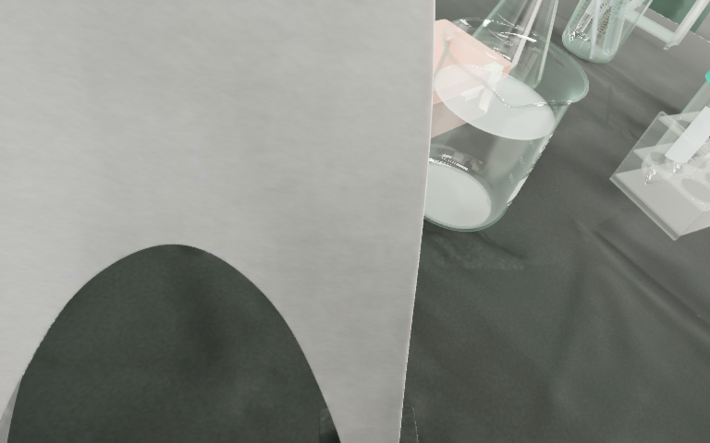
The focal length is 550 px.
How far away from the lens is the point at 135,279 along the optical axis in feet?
0.979

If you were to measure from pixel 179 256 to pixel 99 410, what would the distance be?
95 mm

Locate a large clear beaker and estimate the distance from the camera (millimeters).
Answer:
(514, 78), 383 millimeters

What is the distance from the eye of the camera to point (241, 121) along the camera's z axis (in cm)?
6.3

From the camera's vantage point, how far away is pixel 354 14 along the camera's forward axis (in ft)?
0.179

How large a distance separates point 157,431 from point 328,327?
0.192m

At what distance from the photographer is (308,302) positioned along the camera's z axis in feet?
0.284

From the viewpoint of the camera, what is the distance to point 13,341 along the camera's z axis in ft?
0.296

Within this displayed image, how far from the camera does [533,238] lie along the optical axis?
404 mm

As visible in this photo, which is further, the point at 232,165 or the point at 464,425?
the point at 464,425

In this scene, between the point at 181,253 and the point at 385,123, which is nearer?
the point at 385,123

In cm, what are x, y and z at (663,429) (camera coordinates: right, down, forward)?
(17.5, 11.8, 31.4)

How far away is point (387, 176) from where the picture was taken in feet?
0.228

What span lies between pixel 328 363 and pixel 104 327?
0.702 feet

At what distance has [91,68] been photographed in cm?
5.7

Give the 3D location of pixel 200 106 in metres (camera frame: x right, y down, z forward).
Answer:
(-0.017, -0.013, 0.061)

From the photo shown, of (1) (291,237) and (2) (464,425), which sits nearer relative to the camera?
(1) (291,237)

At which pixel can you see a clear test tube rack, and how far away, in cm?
(669,153), 43.3 cm
